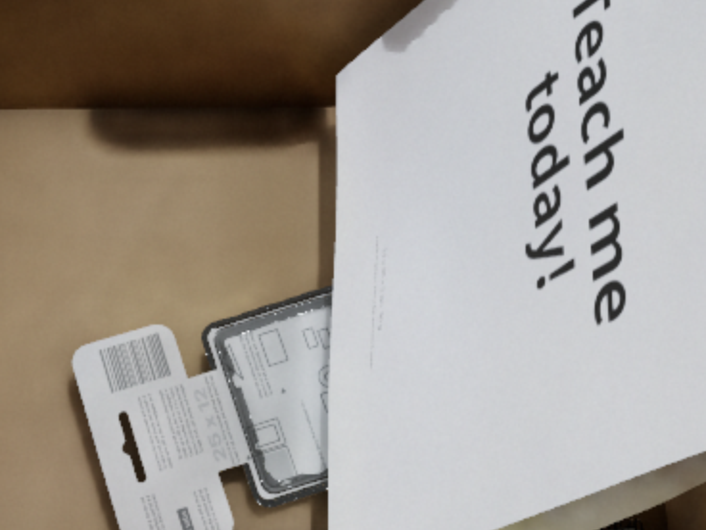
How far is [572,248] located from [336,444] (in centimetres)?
14.9

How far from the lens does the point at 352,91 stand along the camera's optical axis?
2.182 ft

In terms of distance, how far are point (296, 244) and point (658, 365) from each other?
0.267m

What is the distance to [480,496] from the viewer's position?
52.0cm

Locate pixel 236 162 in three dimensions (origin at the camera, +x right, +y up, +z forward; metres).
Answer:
(-0.055, 0.049, 0.710)

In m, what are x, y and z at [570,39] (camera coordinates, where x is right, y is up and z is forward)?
(0.078, 0.080, 0.532)

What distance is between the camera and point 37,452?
646 mm

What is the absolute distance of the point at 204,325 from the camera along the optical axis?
0.673 metres

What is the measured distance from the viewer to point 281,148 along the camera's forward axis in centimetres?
71.4

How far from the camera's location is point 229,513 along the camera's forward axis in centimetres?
61.4

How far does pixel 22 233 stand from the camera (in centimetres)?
69.2

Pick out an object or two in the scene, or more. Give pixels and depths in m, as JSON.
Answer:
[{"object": "blister pack", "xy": [210, 415], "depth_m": 0.630}]

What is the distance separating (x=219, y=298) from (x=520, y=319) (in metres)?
0.195

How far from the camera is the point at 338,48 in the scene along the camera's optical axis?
68.1 centimetres
